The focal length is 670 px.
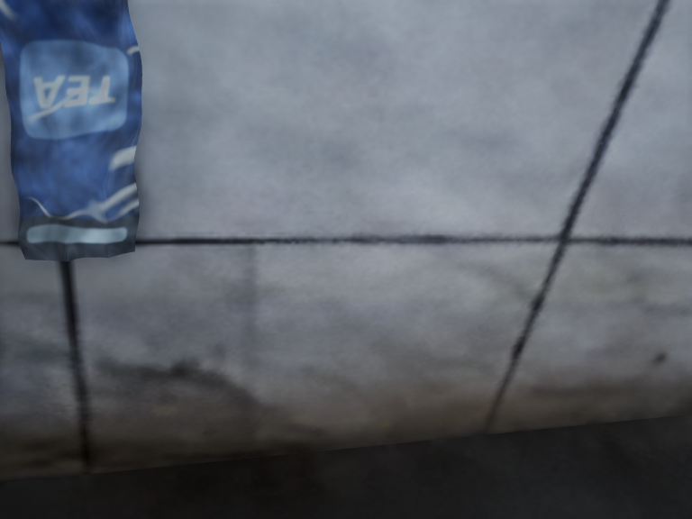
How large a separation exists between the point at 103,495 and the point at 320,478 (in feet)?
0.329

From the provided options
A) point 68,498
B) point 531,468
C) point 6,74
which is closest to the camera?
point 6,74

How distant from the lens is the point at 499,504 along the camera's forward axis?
33.0 cm

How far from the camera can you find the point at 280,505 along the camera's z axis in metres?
0.314

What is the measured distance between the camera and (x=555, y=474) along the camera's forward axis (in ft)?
1.148

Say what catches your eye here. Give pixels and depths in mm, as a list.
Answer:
- blue sachet [87,99]: 204 mm

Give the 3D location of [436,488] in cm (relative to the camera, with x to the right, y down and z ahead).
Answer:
(4.5, 11.3, 33.3)

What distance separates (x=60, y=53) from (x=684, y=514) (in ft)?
1.138

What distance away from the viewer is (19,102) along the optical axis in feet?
0.654

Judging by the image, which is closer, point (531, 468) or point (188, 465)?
point (188, 465)

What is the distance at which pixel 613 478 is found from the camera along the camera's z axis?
35.3 cm

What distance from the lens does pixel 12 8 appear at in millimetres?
184

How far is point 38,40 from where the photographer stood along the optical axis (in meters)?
0.190

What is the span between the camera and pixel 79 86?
0.201 metres

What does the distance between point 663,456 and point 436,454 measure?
5.08 inches

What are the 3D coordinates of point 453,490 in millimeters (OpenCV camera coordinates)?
(53, 114, 333)

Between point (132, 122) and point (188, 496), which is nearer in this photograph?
point (132, 122)
